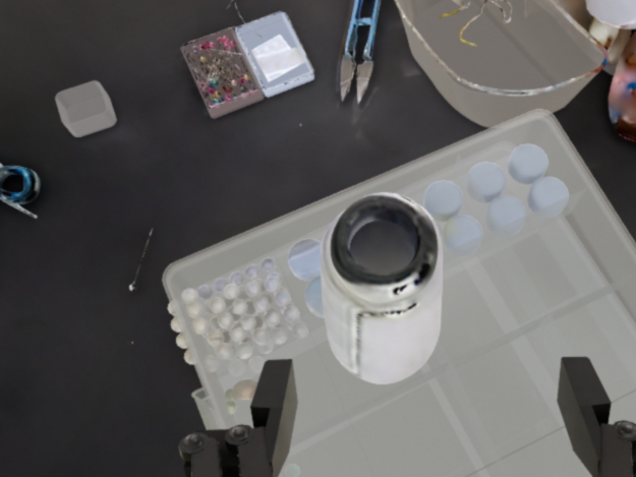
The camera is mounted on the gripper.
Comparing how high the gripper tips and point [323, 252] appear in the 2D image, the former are lower.
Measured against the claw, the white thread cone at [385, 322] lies left.
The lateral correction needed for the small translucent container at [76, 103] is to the left.
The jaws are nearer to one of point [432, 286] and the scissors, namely point [432, 286].
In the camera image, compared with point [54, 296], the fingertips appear lower.
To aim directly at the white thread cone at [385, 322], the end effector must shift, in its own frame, down.
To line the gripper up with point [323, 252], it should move 32 mm left and 11 mm up.
